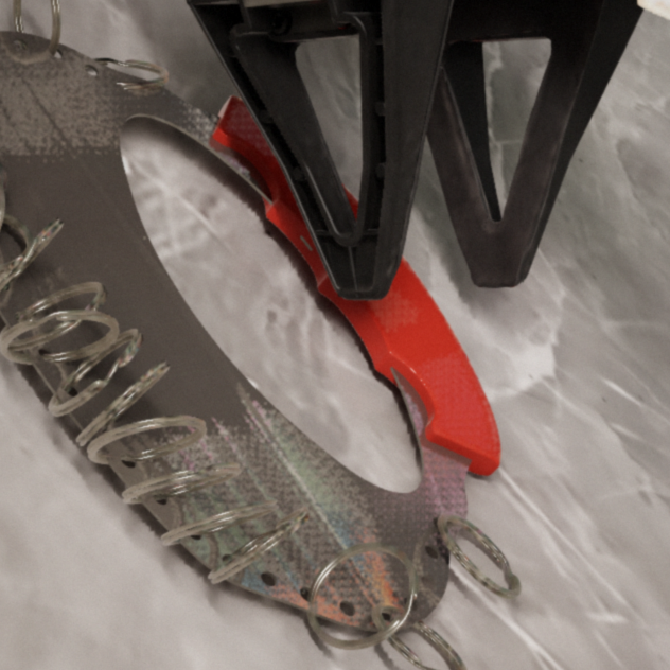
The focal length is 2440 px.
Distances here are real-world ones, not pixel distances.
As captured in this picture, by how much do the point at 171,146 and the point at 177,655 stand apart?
0.165 metres

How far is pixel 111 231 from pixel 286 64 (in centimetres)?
5.9

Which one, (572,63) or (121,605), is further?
(572,63)

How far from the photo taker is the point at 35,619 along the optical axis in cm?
46.5

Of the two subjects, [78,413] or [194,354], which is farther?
[194,354]

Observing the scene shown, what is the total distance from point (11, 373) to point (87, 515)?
0.126ft

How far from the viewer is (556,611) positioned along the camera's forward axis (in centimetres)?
54.6

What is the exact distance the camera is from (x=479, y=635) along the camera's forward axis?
52.7cm

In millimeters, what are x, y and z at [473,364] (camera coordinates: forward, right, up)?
(599, 34, -7)

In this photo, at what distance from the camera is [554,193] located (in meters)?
0.586

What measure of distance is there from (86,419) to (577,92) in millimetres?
151

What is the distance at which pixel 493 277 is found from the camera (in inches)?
23.42

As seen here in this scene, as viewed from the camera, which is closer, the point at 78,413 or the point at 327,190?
the point at 78,413

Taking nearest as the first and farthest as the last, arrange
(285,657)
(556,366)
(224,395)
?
(285,657)
(224,395)
(556,366)

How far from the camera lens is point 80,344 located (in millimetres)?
514

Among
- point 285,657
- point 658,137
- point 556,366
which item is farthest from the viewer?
point 658,137

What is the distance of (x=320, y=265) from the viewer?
22.85 inches

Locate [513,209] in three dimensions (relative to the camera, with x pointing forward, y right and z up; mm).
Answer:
(588, 43, 30)

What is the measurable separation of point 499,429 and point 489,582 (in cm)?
6.8

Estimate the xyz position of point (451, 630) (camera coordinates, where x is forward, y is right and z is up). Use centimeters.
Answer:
(52.4, 2.5, -6.3)

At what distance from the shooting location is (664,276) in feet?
2.218

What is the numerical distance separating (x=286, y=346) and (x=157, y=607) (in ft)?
0.329

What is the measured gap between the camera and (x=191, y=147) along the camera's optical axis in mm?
605
